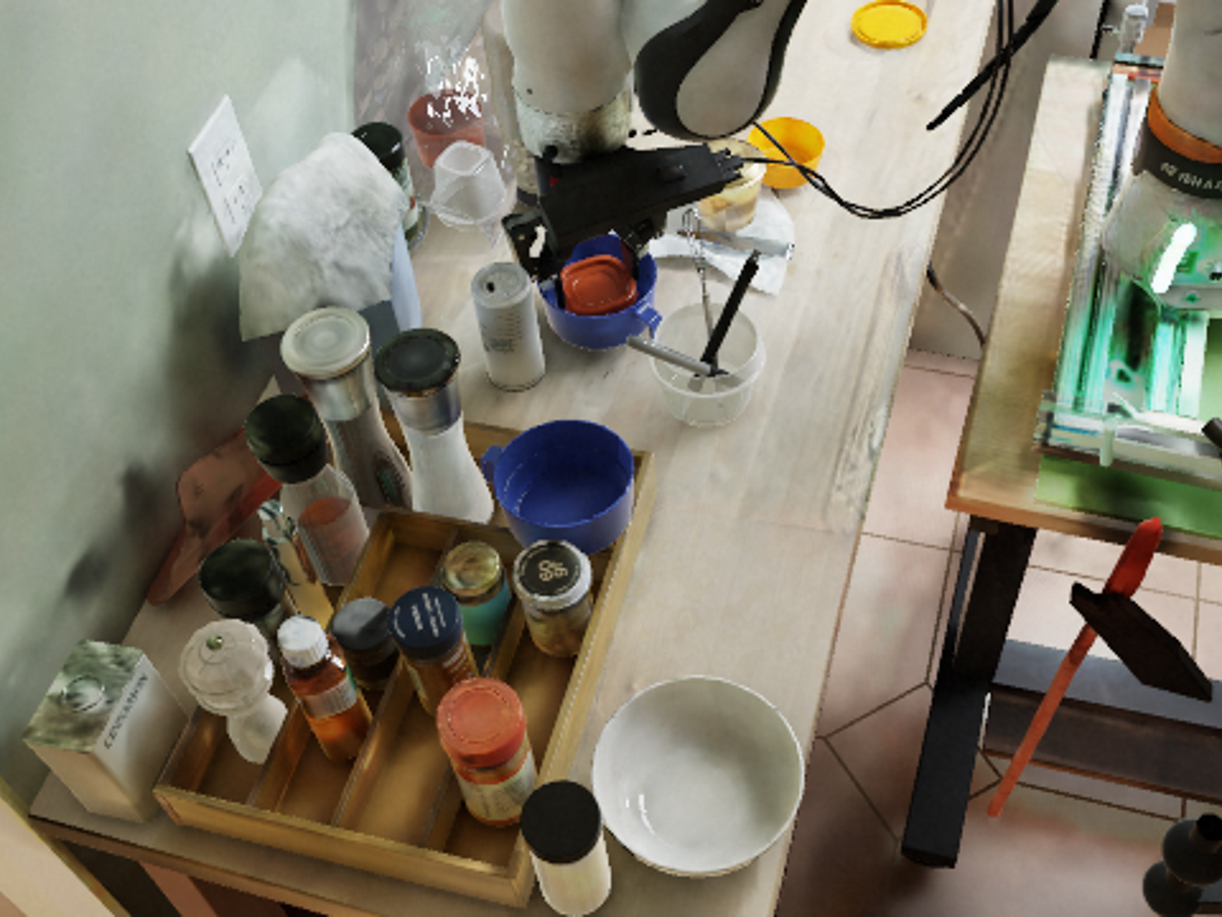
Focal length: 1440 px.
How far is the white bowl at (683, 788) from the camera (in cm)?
97.6
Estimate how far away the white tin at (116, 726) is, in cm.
103.7
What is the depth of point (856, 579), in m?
2.167
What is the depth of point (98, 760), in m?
0.942
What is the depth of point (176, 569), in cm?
109.1
